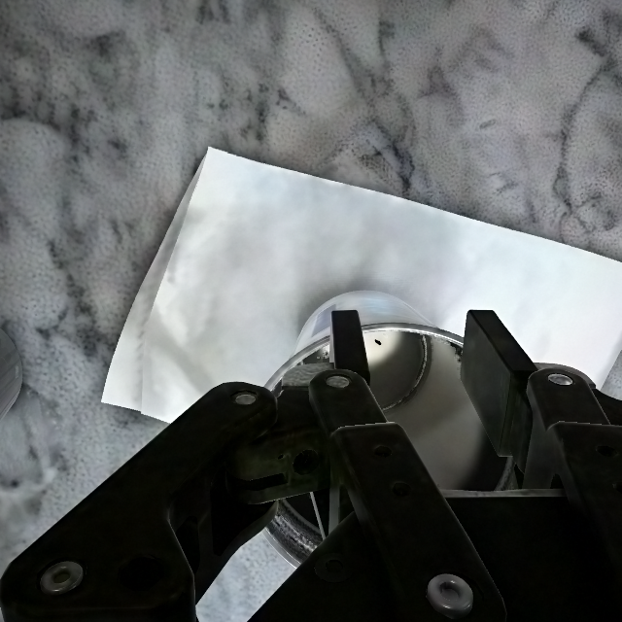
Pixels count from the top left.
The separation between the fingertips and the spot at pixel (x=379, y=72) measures 16.8 centimeters.
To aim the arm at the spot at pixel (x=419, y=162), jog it 2.8 centimeters right and 2.4 centimeters up.
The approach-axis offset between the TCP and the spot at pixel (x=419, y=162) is 14.8 centimeters.
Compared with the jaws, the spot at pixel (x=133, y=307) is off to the left.
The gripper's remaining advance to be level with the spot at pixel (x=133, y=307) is 13.0 centimeters.
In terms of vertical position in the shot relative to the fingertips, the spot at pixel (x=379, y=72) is further up.
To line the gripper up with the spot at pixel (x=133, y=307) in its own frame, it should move 11.0 centimeters left and 4.2 centimeters down.
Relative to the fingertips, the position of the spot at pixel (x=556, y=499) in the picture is lower.
